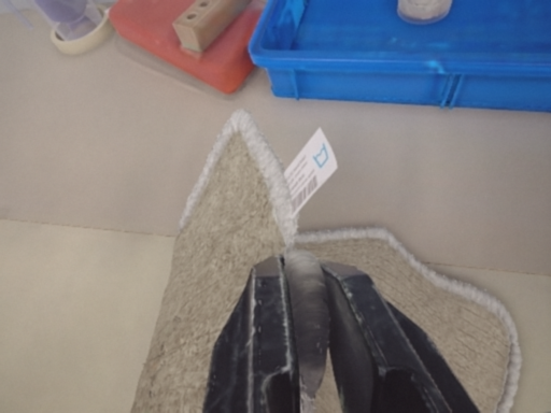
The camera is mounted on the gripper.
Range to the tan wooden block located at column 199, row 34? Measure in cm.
35 cm

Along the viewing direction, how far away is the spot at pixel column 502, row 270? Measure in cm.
24 cm

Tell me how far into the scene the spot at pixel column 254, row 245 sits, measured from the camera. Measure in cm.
13 cm

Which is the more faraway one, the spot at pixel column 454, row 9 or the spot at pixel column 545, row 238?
the spot at pixel column 454, row 9

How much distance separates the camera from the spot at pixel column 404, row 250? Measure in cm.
26 cm

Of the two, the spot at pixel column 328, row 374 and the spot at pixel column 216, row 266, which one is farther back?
the spot at pixel column 328, row 374

